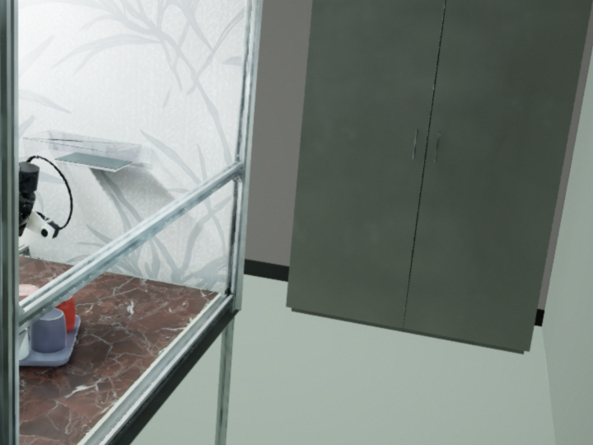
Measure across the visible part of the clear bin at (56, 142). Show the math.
True size ≈ 34.2 cm
Edge pixels: (23, 142), (135, 159)
Size in the image = √((135 − 23)² + (159 − 142)²) = 113 px
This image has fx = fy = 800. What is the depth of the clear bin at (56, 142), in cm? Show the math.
Distance = focal length × true size / size in the image = 800 × 34.2 / 113 = 242.1 cm
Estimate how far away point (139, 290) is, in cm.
237.3
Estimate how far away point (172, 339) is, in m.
2.071
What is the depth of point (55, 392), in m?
1.783
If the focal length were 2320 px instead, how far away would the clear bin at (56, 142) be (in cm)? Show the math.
Distance = focal length × true size / size in the image = 2320 × 34.2 / 113 = 702.2 cm
